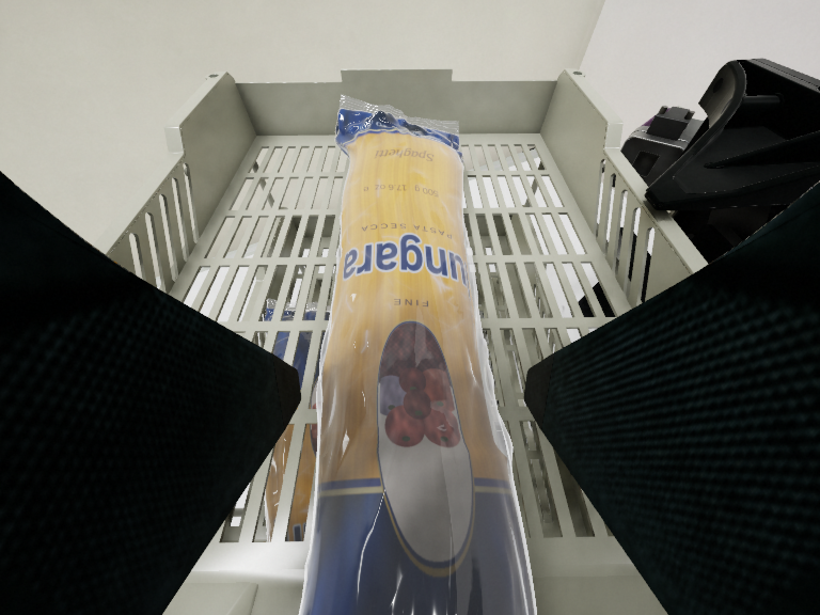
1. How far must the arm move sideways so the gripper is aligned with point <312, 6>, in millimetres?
106mm to the left
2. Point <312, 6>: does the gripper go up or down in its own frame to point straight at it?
up
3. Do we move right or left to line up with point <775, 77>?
right
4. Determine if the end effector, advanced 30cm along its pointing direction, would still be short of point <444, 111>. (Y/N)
N
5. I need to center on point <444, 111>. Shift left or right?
right
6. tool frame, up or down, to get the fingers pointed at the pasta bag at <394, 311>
up
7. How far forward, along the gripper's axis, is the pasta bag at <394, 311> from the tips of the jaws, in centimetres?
0.8cm
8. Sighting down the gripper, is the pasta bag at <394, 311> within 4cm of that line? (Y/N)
Y
